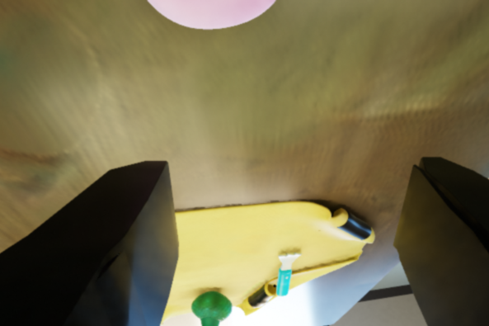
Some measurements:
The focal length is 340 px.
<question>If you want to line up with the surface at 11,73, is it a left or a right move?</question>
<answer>Left.</answer>
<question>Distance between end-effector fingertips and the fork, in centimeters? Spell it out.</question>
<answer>Thirty centimetres.</answer>
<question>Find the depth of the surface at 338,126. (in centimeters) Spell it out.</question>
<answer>Nineteen centimetres.</answer>
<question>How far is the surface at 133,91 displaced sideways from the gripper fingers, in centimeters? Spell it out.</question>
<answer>Left by six centimetres.</answer>
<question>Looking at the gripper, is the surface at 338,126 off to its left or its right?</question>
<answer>Right.</answer>
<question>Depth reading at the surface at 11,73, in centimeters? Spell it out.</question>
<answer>Thirteen centimetres.</answer>
